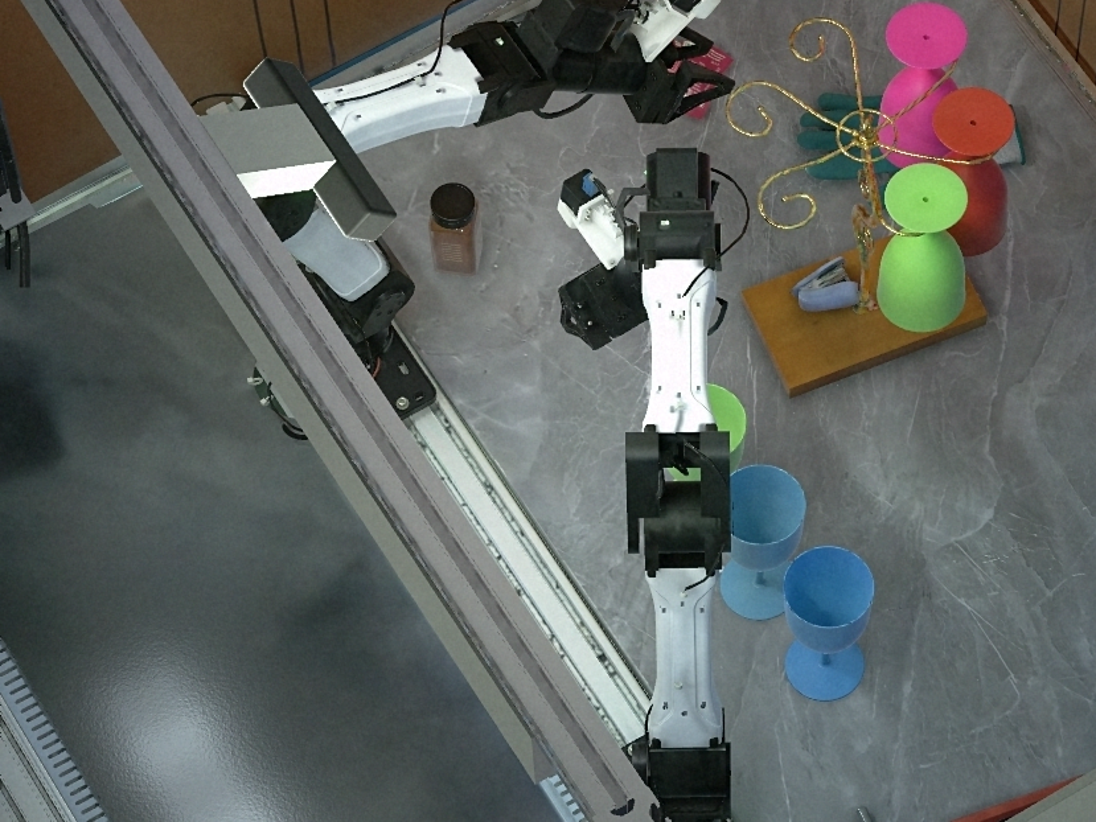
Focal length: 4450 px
Input: How far away from the viewer does the green wine glass seen at (918, 279) sit (feet)? Digits only.
Output: 13.4
Input: Give the 3D distance separating the green wine glass seen at (918, 279) and the blue wine glass seen at (832, 617). Give it in feet. Digits only.
Output: 1.1
